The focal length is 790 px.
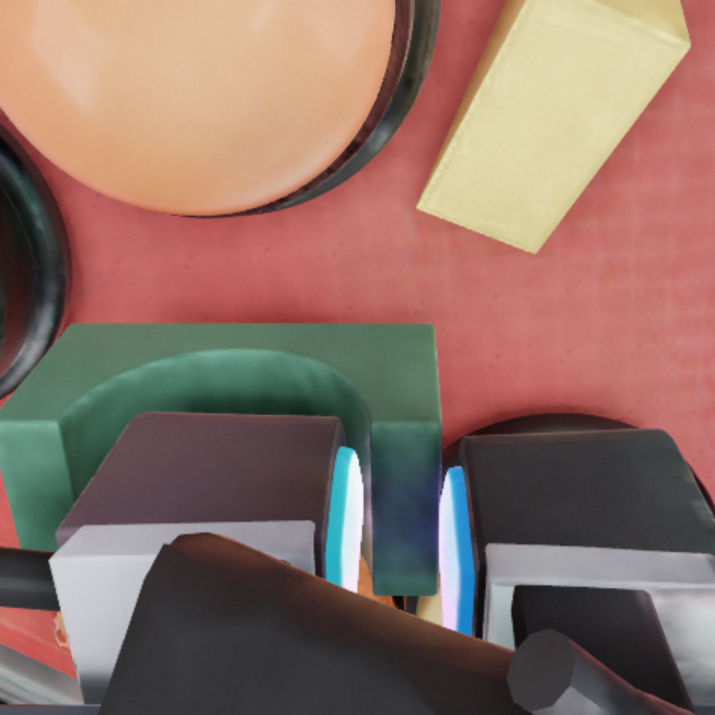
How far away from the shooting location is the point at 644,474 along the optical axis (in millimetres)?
92

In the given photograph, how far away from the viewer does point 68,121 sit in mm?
131

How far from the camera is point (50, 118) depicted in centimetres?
13.2

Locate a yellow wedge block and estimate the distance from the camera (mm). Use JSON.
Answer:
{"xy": [536, 101], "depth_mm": 145}

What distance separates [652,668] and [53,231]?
0.15m

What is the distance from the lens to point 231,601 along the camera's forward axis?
3.8 centimetres

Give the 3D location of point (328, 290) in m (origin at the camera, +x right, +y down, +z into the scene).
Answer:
(-0.007, -0.016, 0.186)

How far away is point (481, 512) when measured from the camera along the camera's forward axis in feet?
0.28

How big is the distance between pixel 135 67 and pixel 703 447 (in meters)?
0.16

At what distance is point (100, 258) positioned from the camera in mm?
185

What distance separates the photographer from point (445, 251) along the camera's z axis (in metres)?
0.18

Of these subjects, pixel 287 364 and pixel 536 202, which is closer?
pixel 287 364

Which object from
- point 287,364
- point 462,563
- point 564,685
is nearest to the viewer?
point 564,685

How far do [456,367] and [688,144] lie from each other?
7.4cm

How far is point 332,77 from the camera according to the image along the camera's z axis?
0.13m

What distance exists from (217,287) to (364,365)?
0.261ft

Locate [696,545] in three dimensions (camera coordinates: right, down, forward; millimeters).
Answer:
(35, 19, 82)

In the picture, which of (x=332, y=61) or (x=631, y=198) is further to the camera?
(x=631, y=198)
